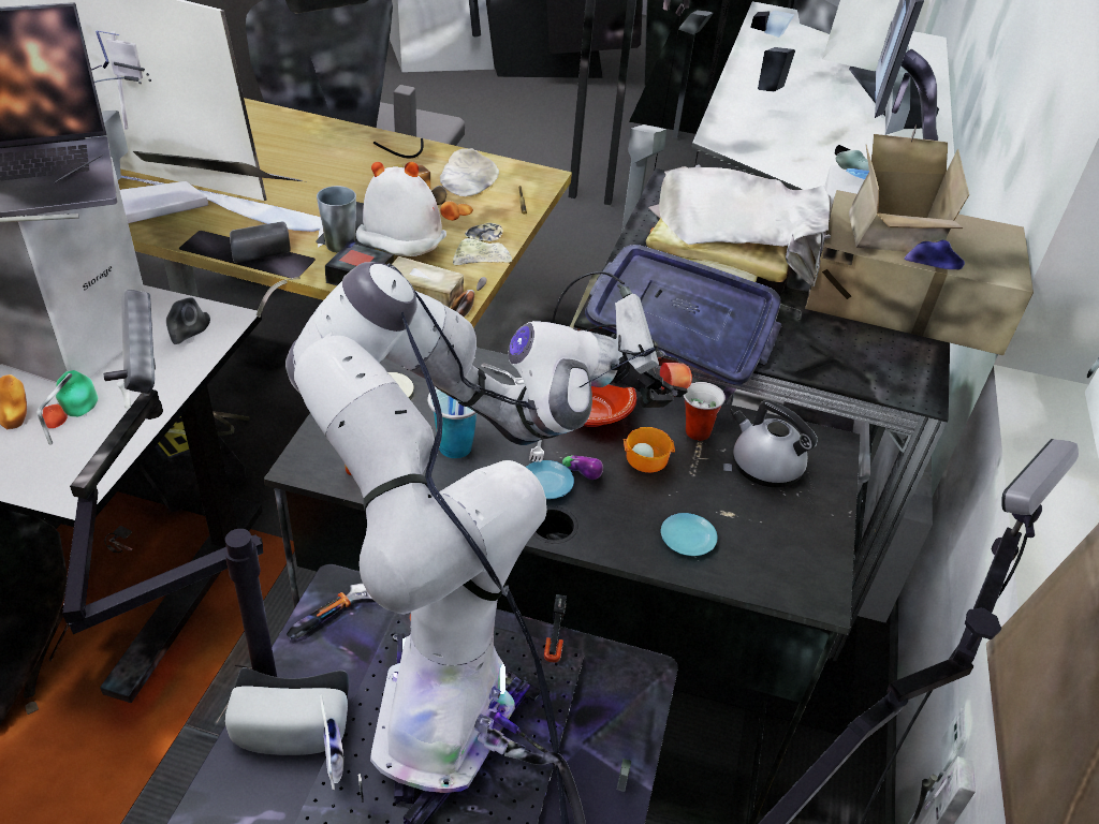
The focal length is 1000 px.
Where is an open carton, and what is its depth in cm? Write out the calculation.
Location: (890, 199)
Edge pixels: (853, 202), (964, 176)
Apparent span = √((964 - 853)² + (202 - 176)²) = 114 px
Physical span ≈ 23.3 cm
Depth = focal length × physical span / apparent span = 1000 × 23.3 / 114 = 204.4 cm
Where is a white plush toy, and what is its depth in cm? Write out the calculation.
Location: (404, 208)
Edge pixels: (396, 255), (417, 164)
Apparent span = √((417 - 396)² + (255 - 164)²) = 93 px
Physical span ≈ 20.6 cm
Depth = focal length × physical span / apparent span = 1000 × 20.6 / 93 = 221.5 cm
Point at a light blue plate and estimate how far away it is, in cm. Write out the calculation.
Location: (693, 532)
Edge pixels: (661, 534), (716, 534)
Apparent span = 716 - 661 = 55 px
Physical span ≈ 9.9 cm
Depth = focal length × physical span / apparent span = 1000 × 9.9 / 55 = 180.0 cm
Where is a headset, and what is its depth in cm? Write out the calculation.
Location: (278, 716)
Edge pixels: (225, 722), (344, 731)
Apparent span = √((344 - 225)² + (731 - 722)²) = 119 px
Physical span ≈ 15.8 cm
Depth = focal length × physical span / apparent span = 1000 × 15.8 / 119 = 132.8 cm
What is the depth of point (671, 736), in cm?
230.3
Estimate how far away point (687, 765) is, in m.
2.252
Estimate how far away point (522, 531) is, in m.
1.209
